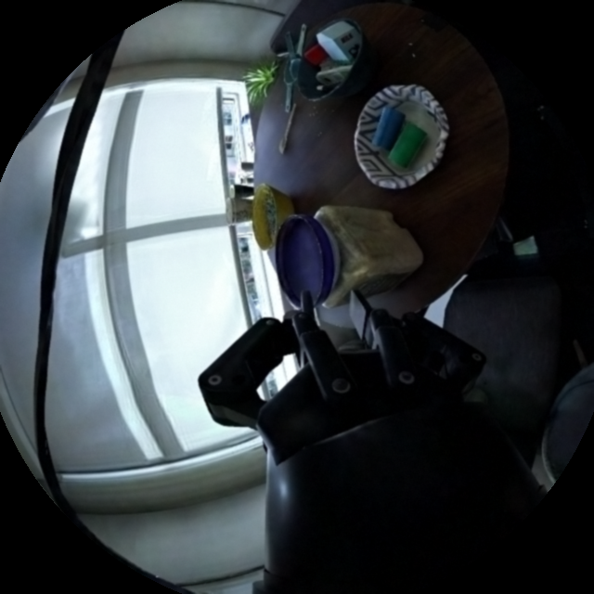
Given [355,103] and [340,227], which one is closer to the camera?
[340,227]

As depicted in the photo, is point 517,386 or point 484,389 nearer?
point 517,386

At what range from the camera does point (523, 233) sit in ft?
2.109

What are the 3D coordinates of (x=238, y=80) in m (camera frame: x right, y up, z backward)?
(-0.426, 1.591, -1.006)

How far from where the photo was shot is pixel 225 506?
33.43 inches

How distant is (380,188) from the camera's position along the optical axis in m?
0.285

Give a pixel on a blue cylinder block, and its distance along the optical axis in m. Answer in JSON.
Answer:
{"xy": [388, 117], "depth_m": 0.196}

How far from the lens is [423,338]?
0.116 meters

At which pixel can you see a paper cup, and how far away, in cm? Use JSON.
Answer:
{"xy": [244, 203], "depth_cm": 58.9}

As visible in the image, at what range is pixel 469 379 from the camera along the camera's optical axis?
77 mm

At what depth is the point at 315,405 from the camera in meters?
0.069

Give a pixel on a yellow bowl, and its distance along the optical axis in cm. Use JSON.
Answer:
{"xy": [281, 198], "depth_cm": 47.6}

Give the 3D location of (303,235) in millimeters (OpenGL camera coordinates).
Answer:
(7, 64, -220)

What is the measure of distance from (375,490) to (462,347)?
0.096 meters

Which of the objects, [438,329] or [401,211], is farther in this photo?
[401,211]

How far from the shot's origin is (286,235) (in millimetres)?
253

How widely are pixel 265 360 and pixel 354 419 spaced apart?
2.76 inches

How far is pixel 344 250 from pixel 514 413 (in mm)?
1114

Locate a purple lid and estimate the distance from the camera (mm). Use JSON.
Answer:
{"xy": [308, 245], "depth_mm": 217}

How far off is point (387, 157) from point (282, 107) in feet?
1.364

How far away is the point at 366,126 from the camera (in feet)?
0.780
